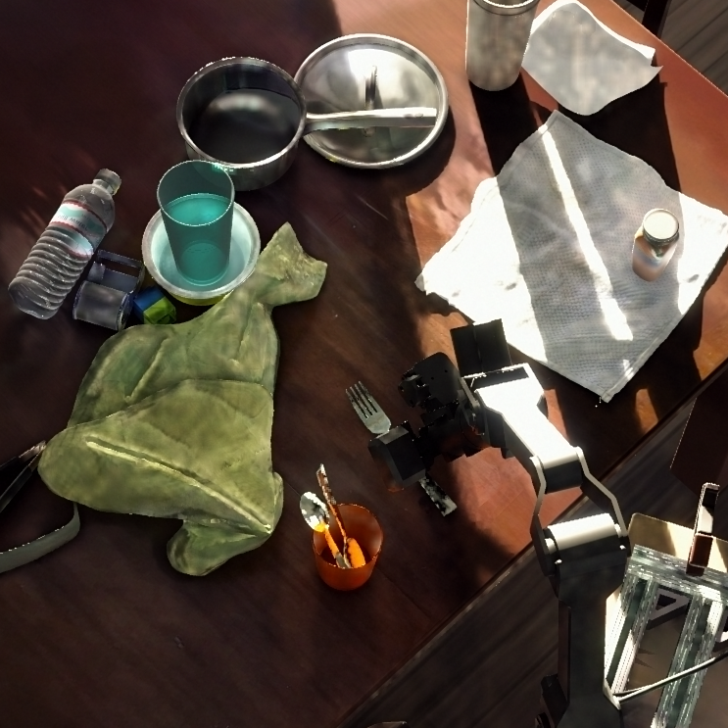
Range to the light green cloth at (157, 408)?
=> roughly 2.74 m
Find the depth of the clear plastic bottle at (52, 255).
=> roughly 2.82 m
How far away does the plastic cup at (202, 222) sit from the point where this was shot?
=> roughly 2.86 m
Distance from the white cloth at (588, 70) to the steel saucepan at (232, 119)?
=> roughly 0.44 m
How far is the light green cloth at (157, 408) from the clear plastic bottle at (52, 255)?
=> roughly 0.23 m
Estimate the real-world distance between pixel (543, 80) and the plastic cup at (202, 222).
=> roughly 0.47 m
